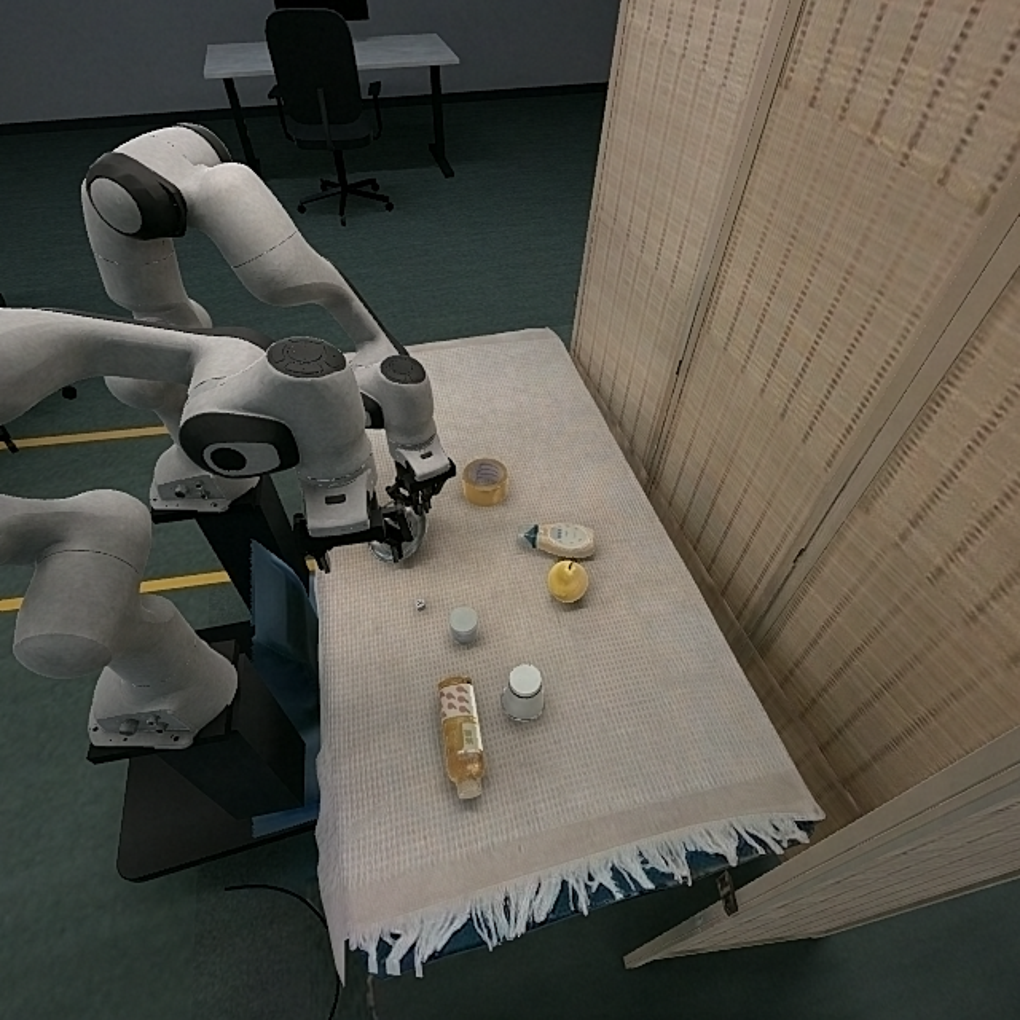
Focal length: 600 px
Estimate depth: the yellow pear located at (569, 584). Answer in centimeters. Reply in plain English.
I'd say 109.4 cm.
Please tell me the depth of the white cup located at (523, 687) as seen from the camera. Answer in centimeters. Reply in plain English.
The camera is 94.3 cm from the white cup located at (523, 687).
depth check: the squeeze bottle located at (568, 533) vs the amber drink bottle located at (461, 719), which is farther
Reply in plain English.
Looks like the squeeze bottle.
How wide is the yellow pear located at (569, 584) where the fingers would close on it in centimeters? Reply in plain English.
I'd estimate 7.3 cm.
